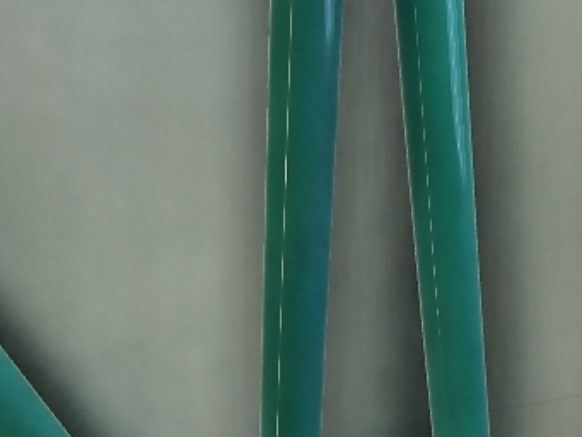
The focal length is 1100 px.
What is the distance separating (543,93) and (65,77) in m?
0.064

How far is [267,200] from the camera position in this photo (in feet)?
0.434

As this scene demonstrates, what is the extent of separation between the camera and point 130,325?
16.5cm

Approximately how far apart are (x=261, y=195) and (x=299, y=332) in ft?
0.086

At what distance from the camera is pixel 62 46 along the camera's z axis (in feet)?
0.487

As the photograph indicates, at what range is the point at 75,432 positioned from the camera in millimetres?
174

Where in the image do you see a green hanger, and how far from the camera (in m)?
(302, 69), 0.123 m

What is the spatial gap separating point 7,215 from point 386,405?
0.063 metres

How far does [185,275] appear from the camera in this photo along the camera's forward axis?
0.161 m

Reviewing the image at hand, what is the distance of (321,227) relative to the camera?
13.2cm

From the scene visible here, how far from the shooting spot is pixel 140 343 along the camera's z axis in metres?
0.167

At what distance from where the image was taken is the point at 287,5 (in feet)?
0.397

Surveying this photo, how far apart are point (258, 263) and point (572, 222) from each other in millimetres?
44

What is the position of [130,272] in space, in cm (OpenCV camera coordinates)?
(-2.4, 0.8, 16.2)

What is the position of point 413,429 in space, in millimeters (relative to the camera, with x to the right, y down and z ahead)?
(19, 32, 170)
